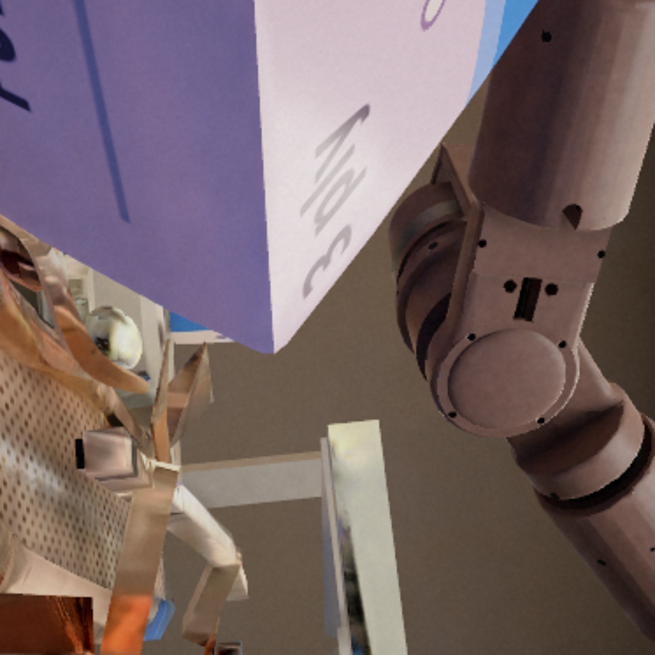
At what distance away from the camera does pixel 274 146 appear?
0.139m

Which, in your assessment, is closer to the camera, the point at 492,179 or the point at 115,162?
the point at 115,162

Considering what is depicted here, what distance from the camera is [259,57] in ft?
0.414

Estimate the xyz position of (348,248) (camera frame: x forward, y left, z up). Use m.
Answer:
(0.179, -0.003, 0.011)

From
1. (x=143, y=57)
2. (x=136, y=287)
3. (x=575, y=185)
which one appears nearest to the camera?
(x=143, y=57)

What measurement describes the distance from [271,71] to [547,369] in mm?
457

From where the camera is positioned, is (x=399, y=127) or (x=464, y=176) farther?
(x=464, y=176)

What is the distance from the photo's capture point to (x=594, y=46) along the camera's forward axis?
0.479 metres

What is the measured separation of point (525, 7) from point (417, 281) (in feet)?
1.352

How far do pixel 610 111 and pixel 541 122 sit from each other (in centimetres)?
2.5

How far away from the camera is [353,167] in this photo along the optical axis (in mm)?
165

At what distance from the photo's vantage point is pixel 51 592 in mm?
846

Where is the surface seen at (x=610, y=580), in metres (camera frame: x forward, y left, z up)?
(0.705, -0.148, -0.133)

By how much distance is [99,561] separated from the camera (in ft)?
3.448

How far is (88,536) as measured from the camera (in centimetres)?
101.5

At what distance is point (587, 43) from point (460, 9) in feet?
1.047

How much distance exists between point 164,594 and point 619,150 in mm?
1002

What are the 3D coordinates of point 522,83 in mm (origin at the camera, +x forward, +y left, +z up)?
(497, -73, 92)

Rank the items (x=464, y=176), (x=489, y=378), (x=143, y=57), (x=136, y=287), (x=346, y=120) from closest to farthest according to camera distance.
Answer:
1. (x=143, y=57)
2. (x=346, y=120)
3. (x=136, y=287)
4. (x=489, y=378)
5. (x=464, y=176)

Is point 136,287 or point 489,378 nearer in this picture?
point 136,287

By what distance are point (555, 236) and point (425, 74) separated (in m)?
0.377

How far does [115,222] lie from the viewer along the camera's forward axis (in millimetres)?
166

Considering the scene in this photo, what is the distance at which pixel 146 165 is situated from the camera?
0.151 meters
